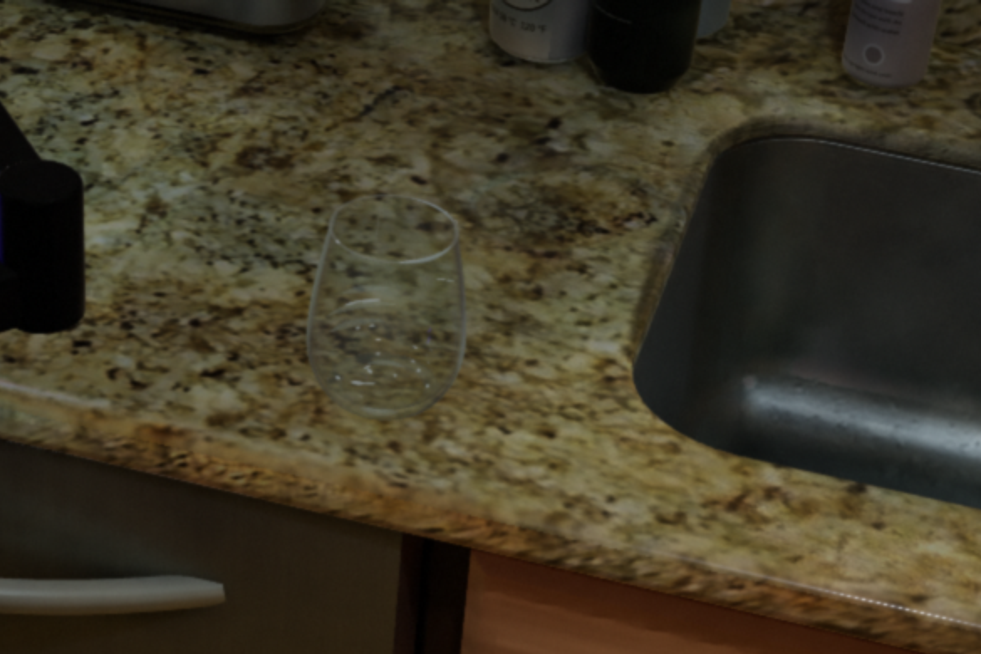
- the drinking glass span: 4.7 inches
- breadth of the drinking glass: 3.2 inches
- depth to the drinking glass: 46.8 inches
